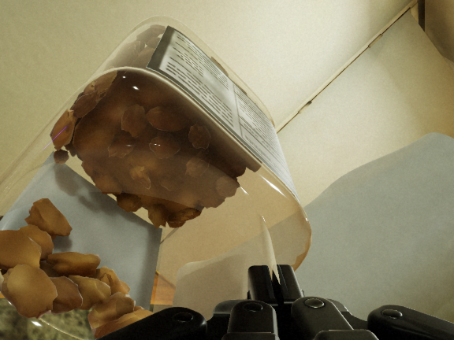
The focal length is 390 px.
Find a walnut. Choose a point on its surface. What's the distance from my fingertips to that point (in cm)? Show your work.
Where the fingertips would meet: pixel (269, 289), depth: about 14.8 cm
Walnut: pixel (25, 286), depth: about 15.3 cm
Forward = object depth - fingertip depth = 15.3 - 14.8 = 0.5 cm
Right of the fingertips: about -9.6 cm
Down from the fingertips: about 0.0 cm
Distance = sqrt(forward^2 + right^2 + down^2) = sqrt(0.5^2 + (-9.6)^2 + 0.0^2) = 9.6 cm
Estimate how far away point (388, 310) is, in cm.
9.9
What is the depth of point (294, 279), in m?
0.128
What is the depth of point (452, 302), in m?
0.299
